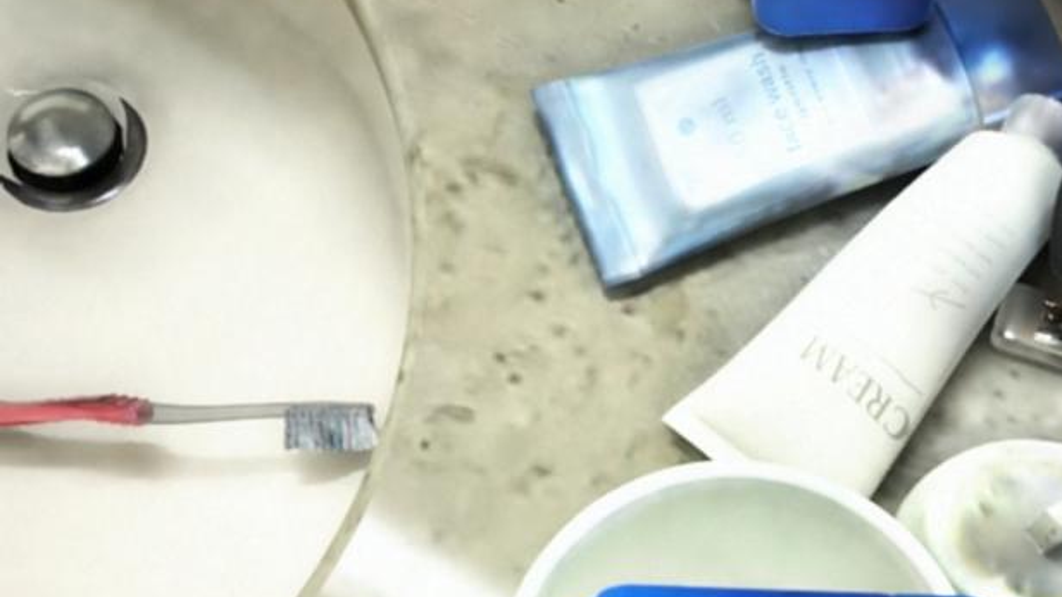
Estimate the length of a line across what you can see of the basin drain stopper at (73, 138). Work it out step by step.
True size ~ 3.5 cm
Opposite edges: (17, 109), (104, 155)
Apparent size = sqrt((104 - 17)**2 + (155 - 109)**2) = 98 px
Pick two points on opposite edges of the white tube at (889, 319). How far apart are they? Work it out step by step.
True size ~ 3.7 cm
Opposite edges: (832, 258), (946, 379)
Apparent size = sqrt((946 - 832)**2 + (379 - 258)**2) = 166 px
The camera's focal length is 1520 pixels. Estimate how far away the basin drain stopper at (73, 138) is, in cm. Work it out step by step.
Distance = focal length * true size / apparent size = 1520 * 3.5 / 98 = 54.3 cm
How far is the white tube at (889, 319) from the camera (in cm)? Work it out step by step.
Distance = focal length * true size / apparent size = 1520 * 3.7 / 166 = 33.9 cm
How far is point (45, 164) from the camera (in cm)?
51.6
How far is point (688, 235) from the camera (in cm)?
34.7
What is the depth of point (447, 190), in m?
0.359
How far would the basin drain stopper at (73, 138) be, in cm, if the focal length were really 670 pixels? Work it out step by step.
Distance = focal length * true size / apparent size = 670 * 3.5 / 98 = 23.9 cm
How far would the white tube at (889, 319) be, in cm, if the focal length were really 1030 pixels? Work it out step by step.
Distance = focal length * true size / apparent size = 1030 * 3.7 / 166 = 23.0 cm
